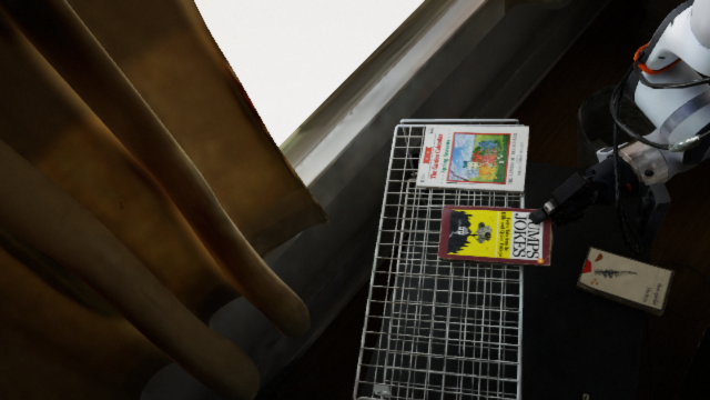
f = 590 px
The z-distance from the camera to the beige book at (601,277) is 1.30 m.
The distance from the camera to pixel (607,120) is 1.83 m.
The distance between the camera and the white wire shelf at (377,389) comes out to 0.92 m.
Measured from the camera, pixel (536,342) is 1.28 m away.
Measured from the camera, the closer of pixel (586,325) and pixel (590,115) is pixel (586,325).
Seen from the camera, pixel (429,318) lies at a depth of 1.36 m.
